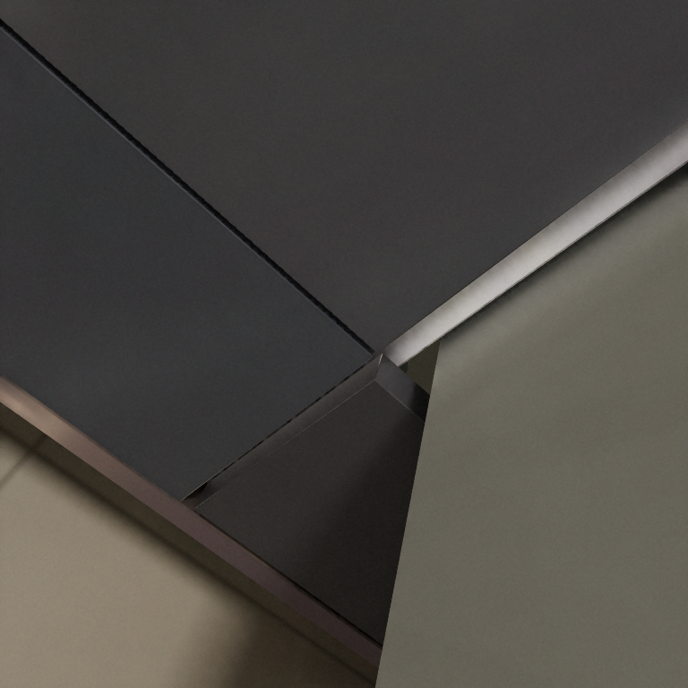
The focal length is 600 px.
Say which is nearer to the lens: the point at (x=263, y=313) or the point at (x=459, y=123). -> The point at (x=459, y=123).
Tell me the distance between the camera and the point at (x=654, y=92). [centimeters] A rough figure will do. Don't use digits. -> Sixteen centimetres.
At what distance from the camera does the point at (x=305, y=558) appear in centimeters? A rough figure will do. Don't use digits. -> Thirty-two centimetres.
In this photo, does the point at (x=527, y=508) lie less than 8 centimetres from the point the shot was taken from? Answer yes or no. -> No.
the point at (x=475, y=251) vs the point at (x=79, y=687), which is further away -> The point at (x=79, y=687).
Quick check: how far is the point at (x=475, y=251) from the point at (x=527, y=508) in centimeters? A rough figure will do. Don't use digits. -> Nine centimetres.
